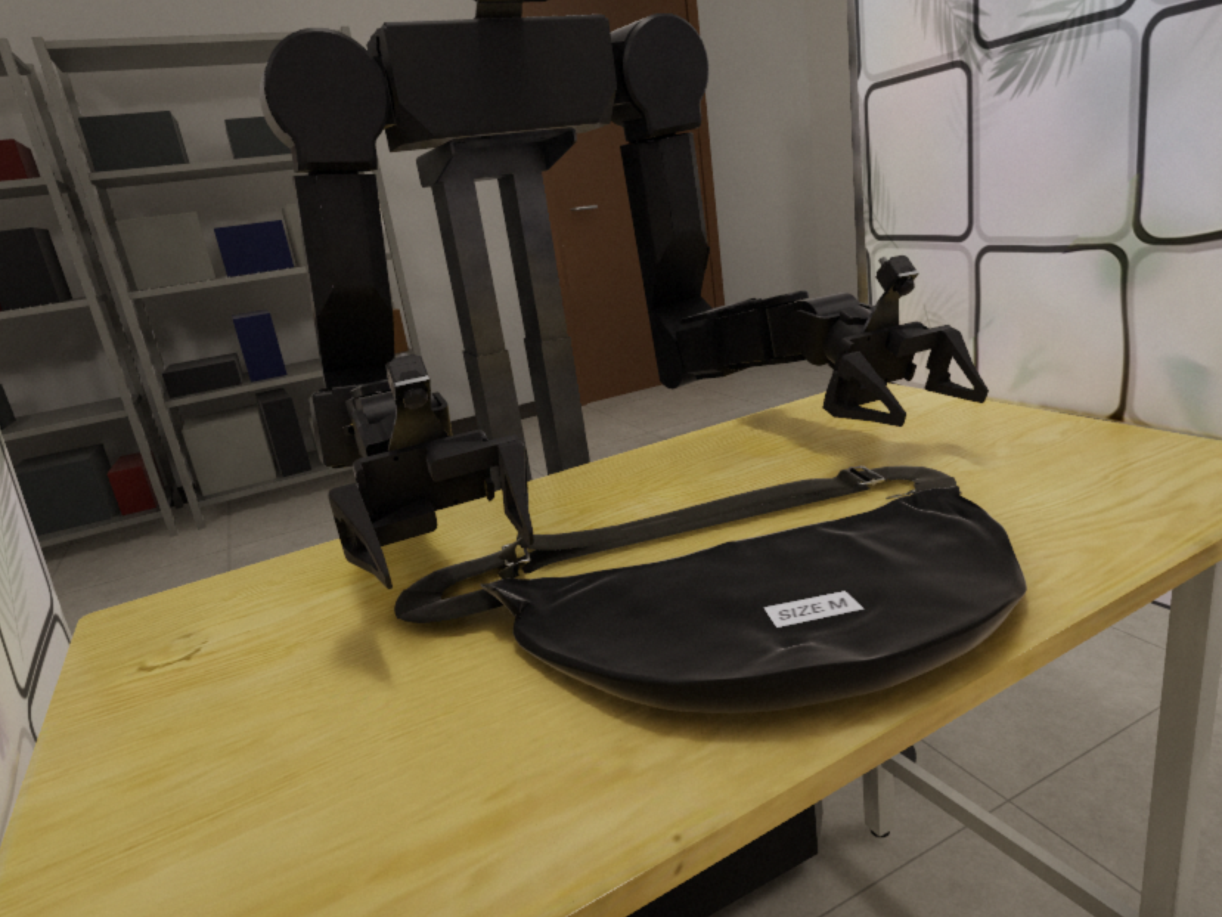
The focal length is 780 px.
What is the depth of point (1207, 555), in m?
0.568
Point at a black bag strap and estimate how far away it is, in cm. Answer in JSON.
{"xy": [803, 492], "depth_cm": 74.1}
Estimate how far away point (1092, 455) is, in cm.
75.4
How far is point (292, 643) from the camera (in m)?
0.609
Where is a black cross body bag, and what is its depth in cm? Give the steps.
Location: (726, 603)
Endpoints: (549, 665), (1018, 563)
Apparent size = sqrt((1018 - 549)^2 + (665 - 563)^2) = 480 px
True size ≈ 33.3 cm
Depth = focal length * true size / apparent size = 780 * 33.3 / 480 = 54.1 cm
